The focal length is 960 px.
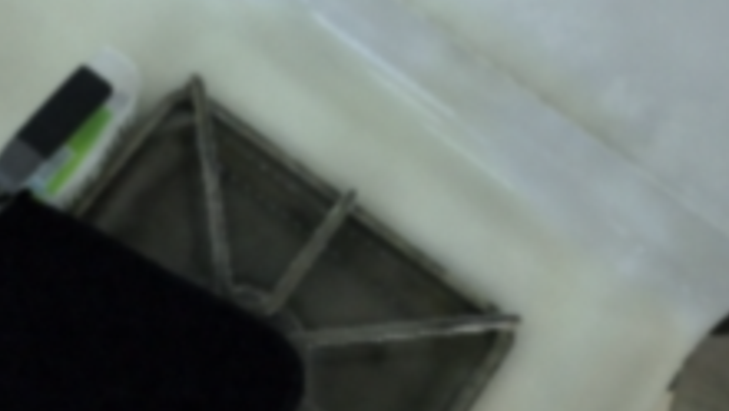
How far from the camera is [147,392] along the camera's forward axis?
0.39 metres

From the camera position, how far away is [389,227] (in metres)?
0.52

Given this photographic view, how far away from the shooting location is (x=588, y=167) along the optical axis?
1.676ft

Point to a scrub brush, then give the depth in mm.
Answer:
[87,140], 460 mm

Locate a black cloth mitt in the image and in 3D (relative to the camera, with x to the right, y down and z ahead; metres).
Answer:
[57,362], at (-0.126, 0.065, 0.378)

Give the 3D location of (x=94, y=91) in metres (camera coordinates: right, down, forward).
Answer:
(-0.124, -0.053, 0.430)

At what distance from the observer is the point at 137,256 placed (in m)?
0.43

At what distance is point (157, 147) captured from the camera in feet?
1.64

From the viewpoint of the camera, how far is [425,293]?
0.52 meters

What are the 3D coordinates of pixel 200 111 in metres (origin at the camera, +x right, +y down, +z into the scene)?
(-0.082, -0.047, 0.471)

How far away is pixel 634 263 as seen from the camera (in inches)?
20.93

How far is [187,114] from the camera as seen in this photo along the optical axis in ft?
1.67

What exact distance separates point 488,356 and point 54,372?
22.7cm
